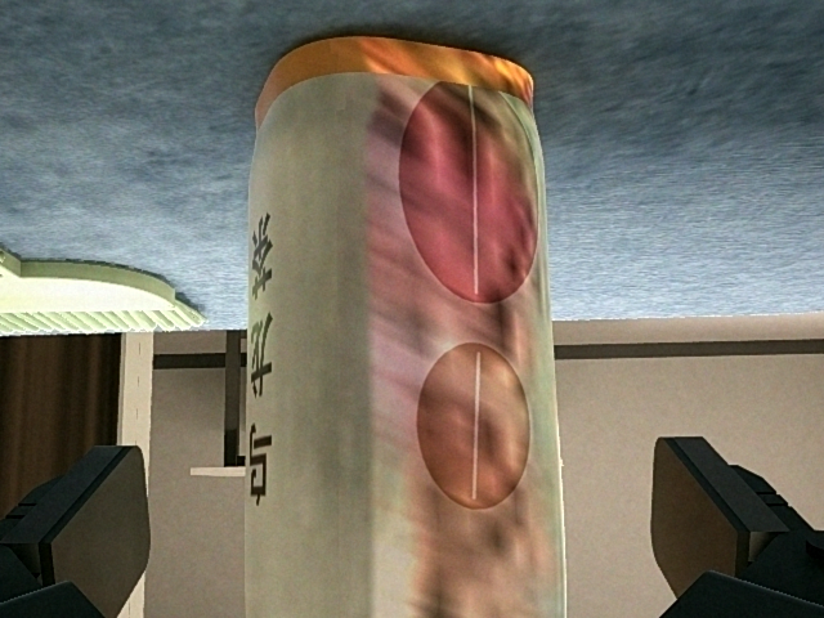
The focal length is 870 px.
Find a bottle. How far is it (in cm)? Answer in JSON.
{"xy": [458, 353], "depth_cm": 17.0}
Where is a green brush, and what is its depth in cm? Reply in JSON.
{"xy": [77, 286], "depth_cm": 37.0}
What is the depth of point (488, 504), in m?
0.17
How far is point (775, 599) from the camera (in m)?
0.08
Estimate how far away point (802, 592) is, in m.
0.09
